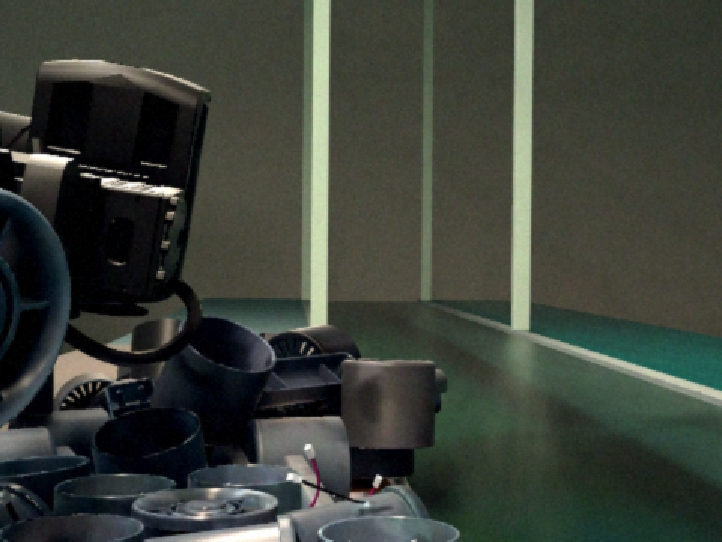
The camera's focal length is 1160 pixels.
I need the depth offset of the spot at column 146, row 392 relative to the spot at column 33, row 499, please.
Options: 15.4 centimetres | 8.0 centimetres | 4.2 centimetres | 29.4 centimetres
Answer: 29.4 centimetres
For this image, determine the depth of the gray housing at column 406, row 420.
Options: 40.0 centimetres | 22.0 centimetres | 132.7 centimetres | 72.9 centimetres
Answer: 72.9 centimetres
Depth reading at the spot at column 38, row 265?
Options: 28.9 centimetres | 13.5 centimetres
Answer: 28.9 centimetres
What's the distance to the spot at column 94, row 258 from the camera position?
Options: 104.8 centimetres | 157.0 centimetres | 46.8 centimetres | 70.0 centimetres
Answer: 46.8 centimetres
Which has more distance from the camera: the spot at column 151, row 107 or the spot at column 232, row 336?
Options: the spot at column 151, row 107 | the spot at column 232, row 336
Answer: the spot at column 232, row 336
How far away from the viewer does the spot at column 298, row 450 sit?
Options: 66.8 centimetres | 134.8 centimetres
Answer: 66.8 centimetres
